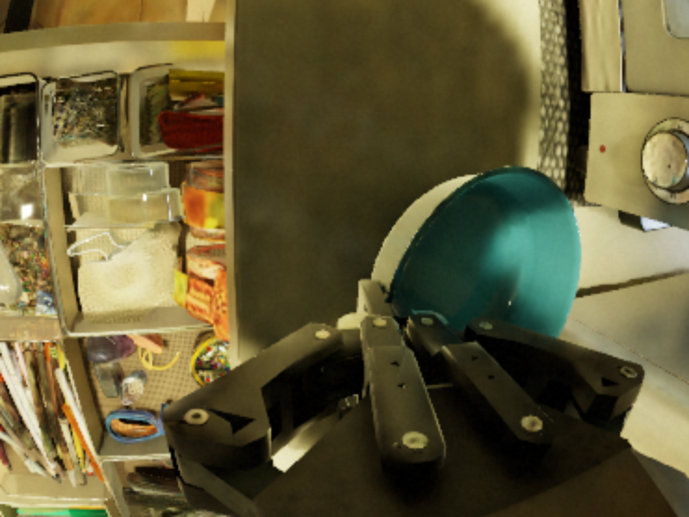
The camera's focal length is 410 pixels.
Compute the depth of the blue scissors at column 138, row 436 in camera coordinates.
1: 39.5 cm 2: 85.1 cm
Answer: 1
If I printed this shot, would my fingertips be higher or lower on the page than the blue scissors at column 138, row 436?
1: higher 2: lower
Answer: 1
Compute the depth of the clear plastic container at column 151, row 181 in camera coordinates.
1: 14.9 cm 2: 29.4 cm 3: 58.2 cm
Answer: 2
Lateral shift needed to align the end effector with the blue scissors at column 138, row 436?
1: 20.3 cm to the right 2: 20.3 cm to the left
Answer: 2
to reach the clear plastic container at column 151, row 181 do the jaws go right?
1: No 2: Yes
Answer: 1
